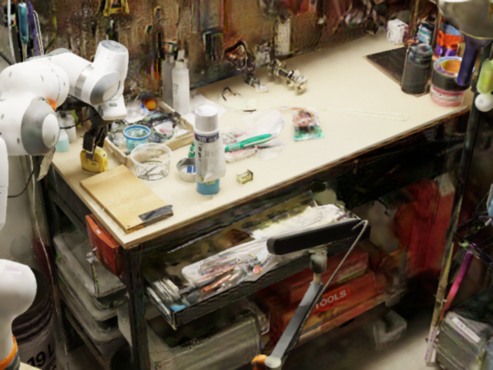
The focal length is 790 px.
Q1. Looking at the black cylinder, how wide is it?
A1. Approx. 0.08 metres

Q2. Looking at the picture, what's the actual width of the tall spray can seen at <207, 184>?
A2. Approx. 0.08 metres

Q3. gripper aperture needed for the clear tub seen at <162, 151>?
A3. Approx. 0.10 metres

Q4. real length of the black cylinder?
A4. Approx. 0.17 metres

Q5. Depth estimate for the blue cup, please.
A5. Approx. 2.35 metres

